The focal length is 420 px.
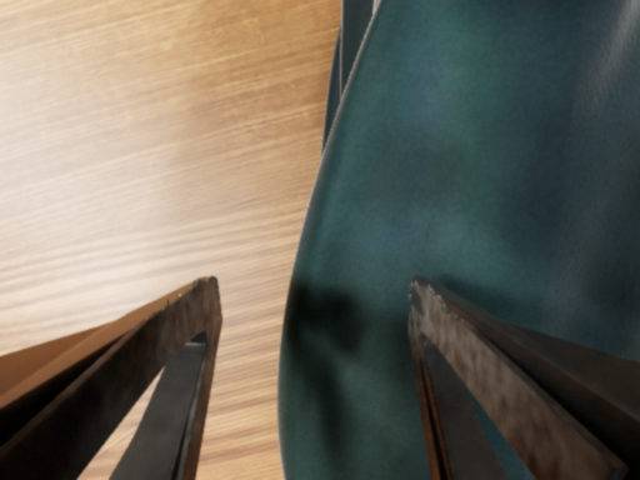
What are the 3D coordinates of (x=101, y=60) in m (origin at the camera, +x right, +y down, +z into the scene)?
(-0.107, -0.088, 0.207)

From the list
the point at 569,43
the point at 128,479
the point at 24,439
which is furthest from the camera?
the point at 569,43

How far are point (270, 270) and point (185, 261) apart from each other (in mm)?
41

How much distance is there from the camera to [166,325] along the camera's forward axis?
0.07m

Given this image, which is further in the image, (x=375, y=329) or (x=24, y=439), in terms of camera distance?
(x=375, y=329)

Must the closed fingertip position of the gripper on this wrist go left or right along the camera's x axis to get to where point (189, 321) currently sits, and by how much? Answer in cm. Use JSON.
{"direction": "left", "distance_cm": 2.3}

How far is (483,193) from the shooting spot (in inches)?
4.10

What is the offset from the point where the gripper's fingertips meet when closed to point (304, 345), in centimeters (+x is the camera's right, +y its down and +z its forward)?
(-0.4, 1.6, 1.8)

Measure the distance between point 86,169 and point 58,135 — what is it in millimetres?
22

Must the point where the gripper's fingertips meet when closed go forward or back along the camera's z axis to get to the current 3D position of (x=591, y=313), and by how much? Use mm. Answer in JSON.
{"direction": "forward", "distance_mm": 19}

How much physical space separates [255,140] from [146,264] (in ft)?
0.26

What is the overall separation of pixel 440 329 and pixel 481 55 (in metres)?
0.07

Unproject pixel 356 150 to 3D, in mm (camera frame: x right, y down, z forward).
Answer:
(9, -23, 107)

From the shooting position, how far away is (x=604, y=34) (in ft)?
0.33

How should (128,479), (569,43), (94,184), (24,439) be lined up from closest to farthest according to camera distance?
(24,439) → (128,479) → (569,43) → (94,184)

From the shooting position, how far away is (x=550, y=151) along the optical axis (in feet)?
0.34

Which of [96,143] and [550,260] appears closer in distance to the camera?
[550,260]

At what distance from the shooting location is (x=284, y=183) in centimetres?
20.5

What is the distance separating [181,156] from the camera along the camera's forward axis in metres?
0.21

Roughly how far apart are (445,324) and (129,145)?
0.611 feet

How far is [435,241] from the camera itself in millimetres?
109

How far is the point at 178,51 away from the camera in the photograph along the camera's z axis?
0.21 m

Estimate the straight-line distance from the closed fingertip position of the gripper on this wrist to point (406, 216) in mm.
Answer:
32

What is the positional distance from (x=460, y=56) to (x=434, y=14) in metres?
0.01

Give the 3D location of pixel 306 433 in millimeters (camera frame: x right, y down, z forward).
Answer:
(-4, 56, 123)

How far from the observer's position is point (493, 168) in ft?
0.34

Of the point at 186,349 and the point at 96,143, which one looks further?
the point at 96,143
